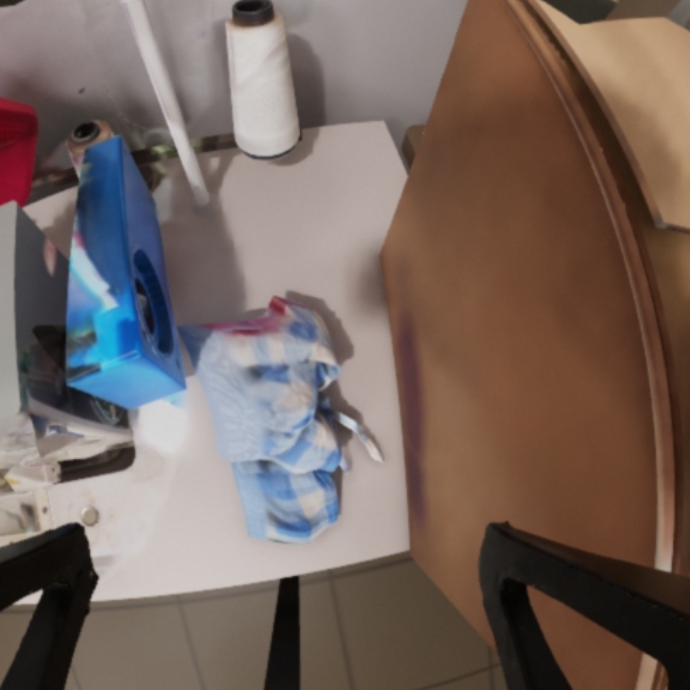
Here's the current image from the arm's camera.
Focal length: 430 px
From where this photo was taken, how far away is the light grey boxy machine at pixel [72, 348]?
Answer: approximately 255 mm
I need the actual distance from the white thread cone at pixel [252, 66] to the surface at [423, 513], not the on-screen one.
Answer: approximately 439 mm
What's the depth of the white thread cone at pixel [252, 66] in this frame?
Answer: approximately 333 mm
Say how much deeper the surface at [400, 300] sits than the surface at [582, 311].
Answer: approximately 279 mm
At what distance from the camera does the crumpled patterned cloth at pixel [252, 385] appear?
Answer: approximately 353 mm
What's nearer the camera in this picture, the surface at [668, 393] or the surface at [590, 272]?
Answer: the surface at [668, 393]
